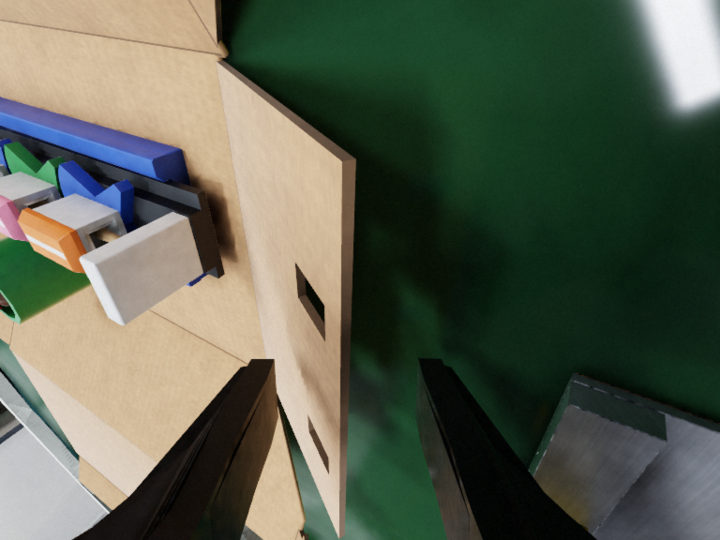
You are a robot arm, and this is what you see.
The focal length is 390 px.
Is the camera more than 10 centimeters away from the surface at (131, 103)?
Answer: Yes
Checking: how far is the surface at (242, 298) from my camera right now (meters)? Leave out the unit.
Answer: 0.192
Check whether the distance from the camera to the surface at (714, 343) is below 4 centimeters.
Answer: No
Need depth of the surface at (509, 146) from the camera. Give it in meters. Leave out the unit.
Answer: 0.096
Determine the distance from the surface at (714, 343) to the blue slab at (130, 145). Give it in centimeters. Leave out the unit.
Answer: 20.1
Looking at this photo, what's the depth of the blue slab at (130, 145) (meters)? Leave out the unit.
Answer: 0.155
